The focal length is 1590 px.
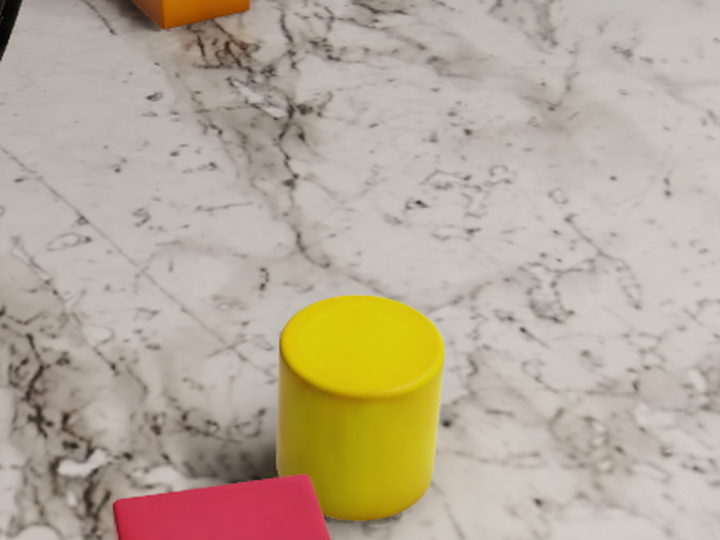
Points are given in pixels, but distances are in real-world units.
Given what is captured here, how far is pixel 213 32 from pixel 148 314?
0.134 metres

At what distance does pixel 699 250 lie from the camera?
1.215 ft

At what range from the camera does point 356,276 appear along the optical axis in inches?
14.00

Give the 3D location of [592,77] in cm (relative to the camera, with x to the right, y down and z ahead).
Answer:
(6.4, -5.3, 43.7)

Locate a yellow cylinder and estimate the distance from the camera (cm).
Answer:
[364, 378], 27.7 cm

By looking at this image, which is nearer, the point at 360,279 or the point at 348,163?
the point at 360,279

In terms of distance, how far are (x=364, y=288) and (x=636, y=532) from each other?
0.088 meters

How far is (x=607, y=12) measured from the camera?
18.52 inches

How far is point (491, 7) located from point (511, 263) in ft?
0.432

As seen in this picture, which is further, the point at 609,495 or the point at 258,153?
the point at 258,153

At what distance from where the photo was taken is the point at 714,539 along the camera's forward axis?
0.962 ft

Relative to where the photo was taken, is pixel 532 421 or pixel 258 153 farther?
pixel 258 153

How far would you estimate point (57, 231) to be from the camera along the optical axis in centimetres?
36.5

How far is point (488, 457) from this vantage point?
1.012 ft

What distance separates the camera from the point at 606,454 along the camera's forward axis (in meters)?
0.311

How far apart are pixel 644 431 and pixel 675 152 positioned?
0.365 feet

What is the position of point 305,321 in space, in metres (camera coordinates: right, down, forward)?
(-0.010, 0.009, 0.290)

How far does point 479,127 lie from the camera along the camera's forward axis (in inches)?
16.24
